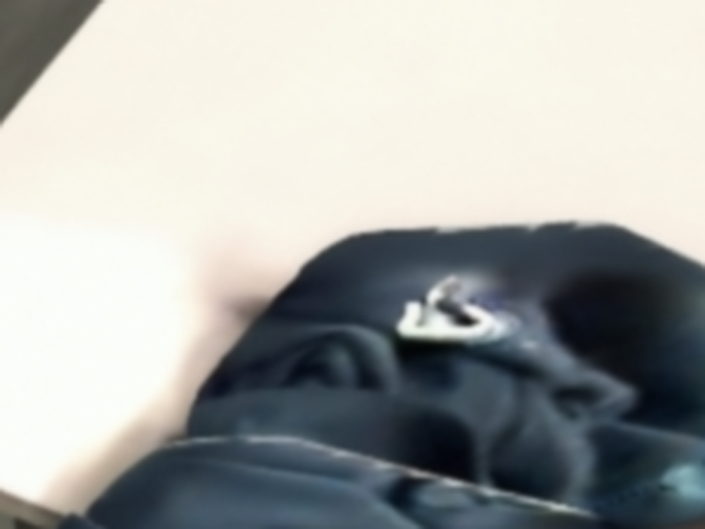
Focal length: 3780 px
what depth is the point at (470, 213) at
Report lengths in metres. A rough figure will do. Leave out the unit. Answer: 2.4
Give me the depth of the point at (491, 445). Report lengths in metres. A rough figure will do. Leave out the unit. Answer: 2.2
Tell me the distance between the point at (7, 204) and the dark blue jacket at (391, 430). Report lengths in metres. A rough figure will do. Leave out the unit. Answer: 0.3
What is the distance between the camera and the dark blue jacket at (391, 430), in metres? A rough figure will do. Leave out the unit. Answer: 2.2
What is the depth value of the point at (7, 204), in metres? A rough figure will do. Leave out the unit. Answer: 2.5
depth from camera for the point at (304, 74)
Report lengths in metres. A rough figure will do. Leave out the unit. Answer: 2.5
